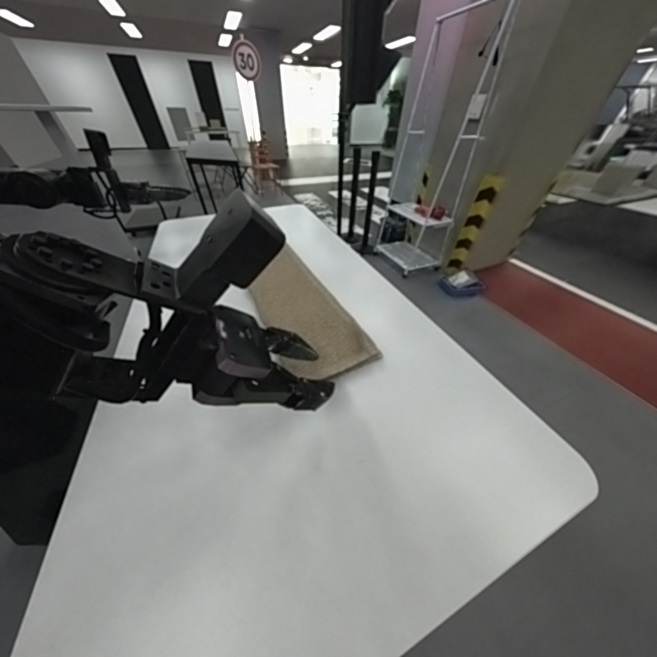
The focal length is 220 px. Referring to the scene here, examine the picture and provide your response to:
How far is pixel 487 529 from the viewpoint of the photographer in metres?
0.233

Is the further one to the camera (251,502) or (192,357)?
(251,502)

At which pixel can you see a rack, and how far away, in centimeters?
(410, 260), 197.4 centimeters

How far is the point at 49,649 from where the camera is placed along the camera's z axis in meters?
0.182

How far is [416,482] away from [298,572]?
0.152 meters

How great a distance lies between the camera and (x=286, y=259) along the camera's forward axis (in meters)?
0.639

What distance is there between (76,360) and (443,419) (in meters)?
0.384

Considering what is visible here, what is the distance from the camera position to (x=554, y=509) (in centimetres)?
24.4

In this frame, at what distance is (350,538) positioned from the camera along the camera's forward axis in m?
0.228

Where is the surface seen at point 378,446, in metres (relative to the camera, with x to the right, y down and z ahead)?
(0.066, 0.155, 0.290)

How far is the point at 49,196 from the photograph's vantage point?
1.735ft

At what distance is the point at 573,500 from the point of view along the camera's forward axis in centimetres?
25.0

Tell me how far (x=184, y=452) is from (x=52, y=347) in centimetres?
22.8

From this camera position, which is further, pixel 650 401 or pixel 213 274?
pixel 650 401

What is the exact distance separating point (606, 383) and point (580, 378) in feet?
0.418

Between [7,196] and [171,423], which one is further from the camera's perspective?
[7,196]

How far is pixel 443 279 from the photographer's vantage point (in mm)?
1946

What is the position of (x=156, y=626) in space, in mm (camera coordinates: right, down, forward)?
(-147, 255, 190)
